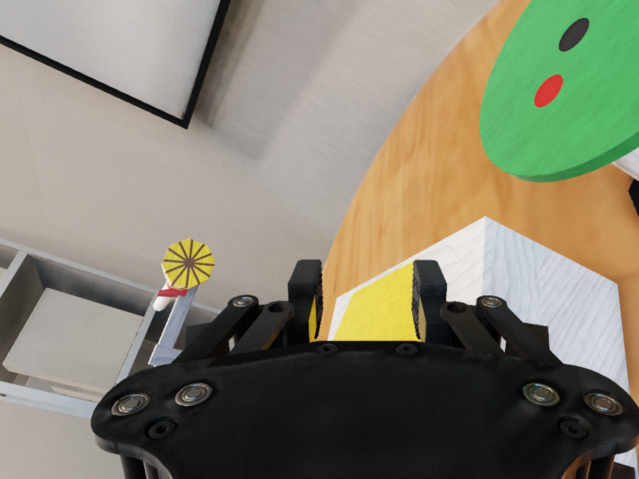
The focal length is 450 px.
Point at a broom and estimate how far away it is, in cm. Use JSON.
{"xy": [196, 256], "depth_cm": 27.4}
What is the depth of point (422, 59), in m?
0.555
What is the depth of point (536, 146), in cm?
17.0
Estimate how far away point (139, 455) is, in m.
0.068
